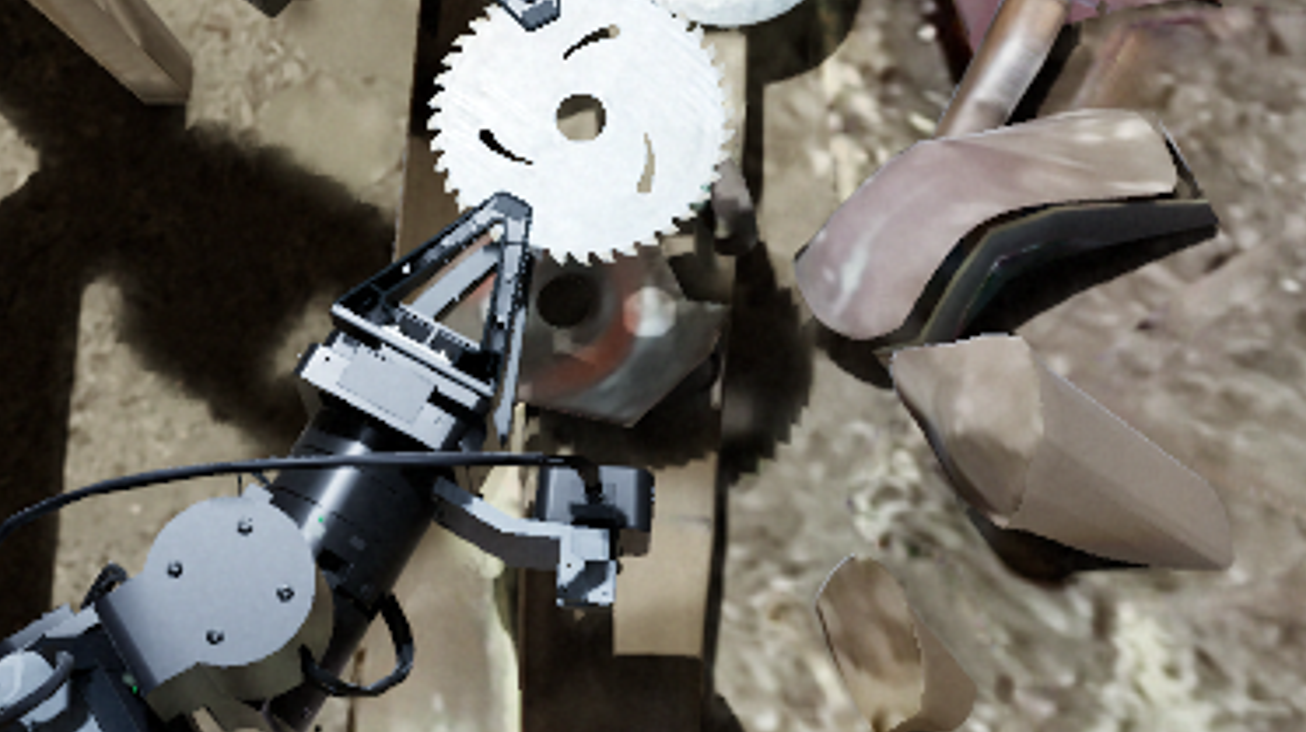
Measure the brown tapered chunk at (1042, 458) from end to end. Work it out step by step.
Real size ≈ 14.2 cm
Endpoints: (905, 350), (1185, 570)
Size in pixels = sqrt((1185 - 905)^2 + (570 - 350)^2) = 356 px
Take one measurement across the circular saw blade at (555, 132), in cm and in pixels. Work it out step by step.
Real size ≈ 10.8 cm
Endpoints: (451, 170), (724, 72)
Size in pixels = sqrt((724 - 451)^2 + (170 - 72)^2) = 290 px
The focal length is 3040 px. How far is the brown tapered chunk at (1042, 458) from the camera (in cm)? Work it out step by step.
Distance = focal length * real size / size in pixels = 3040 * 14.2 / 356 = 121.3 cm
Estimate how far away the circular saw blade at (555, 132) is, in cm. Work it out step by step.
Distance = focal length * real size / size in pixels = 3040 * 10.8 / 290 = 113.2 cm
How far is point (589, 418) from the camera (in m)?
1.225
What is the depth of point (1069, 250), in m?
1.256
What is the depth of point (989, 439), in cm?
117.4
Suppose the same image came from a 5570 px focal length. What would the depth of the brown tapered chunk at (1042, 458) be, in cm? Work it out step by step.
Distance = focal length * real size / size in pixels = 5570 * 14.2 / 356 = 222.2 cm
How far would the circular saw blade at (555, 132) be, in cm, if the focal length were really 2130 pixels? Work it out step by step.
Distance = focal length * real size / size in pixels = 2130 * 10.8 / 290 = 79.3 cm
